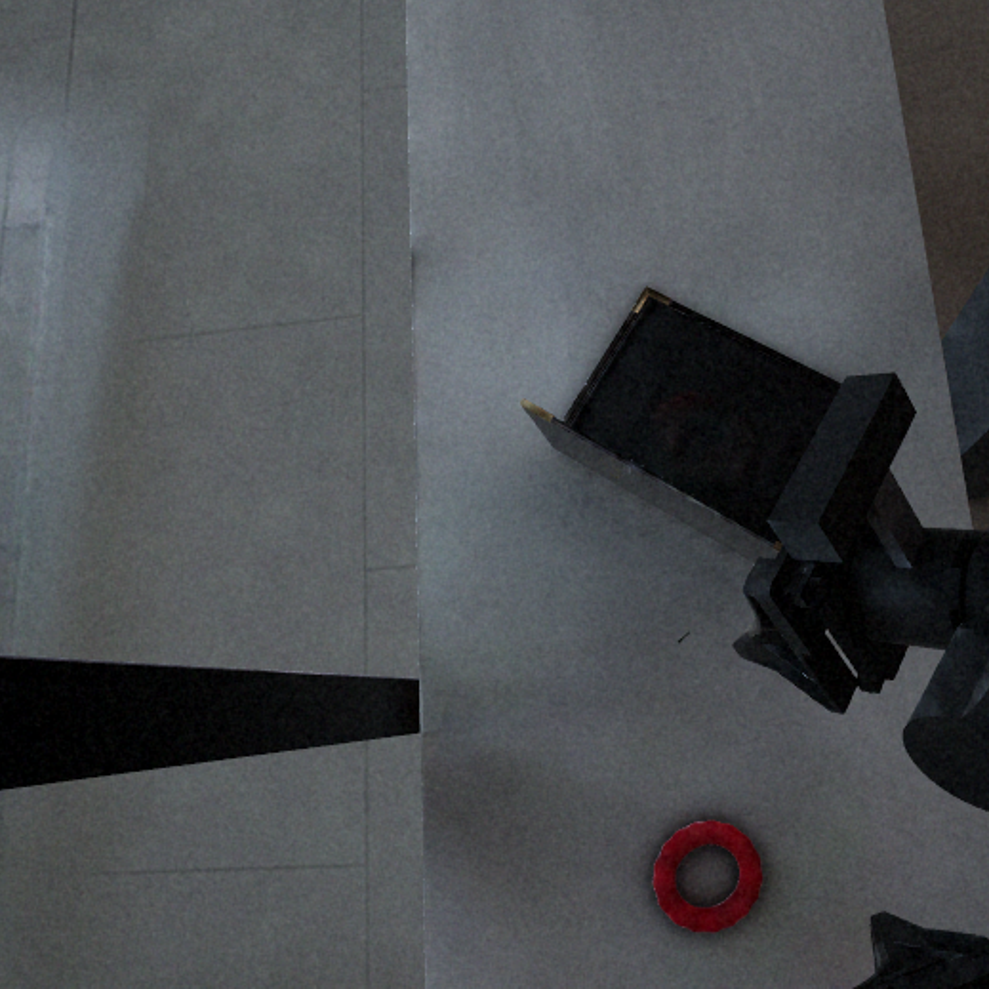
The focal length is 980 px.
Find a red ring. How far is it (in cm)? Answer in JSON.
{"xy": [706, 829], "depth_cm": 73.1}
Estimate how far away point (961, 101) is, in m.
1.650
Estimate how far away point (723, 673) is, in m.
0.773
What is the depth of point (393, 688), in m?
0.794
